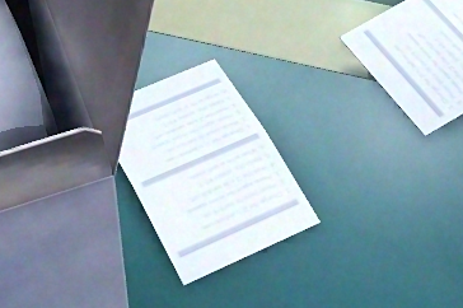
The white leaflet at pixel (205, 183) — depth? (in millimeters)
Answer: about 366 mm
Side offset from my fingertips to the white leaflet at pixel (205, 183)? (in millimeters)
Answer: right: 20 mm
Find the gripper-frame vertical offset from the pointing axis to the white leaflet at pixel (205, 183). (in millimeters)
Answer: down: 97 mm
